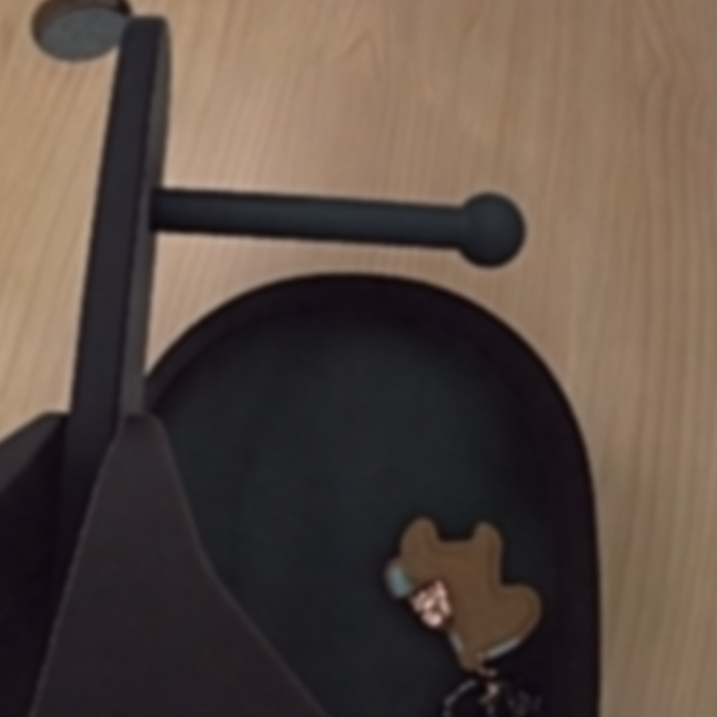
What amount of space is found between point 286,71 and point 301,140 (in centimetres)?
3.6

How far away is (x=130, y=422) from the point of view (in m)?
0.07

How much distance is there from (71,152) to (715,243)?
30.5cm

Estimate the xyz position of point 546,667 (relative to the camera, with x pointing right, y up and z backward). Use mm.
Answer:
(70, -110, -249)

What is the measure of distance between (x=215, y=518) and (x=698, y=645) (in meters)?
0.22

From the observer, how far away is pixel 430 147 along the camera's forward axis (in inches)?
12.68

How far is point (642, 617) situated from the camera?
0.29m

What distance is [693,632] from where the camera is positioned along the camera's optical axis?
29.4 cm

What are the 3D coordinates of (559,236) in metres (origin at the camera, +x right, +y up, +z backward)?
(0.090, 0.052, -0.324)

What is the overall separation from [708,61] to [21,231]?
36.9 cm

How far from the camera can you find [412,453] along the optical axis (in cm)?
25.9

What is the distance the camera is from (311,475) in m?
0.25

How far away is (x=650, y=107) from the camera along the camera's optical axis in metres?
0.35

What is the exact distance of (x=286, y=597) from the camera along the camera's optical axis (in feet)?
0.79

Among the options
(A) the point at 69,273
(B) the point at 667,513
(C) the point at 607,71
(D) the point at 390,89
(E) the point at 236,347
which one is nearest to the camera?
(E) the point at 236,347

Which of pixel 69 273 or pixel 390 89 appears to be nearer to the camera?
pixel 69 273

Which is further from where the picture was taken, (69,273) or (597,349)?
(597,349)

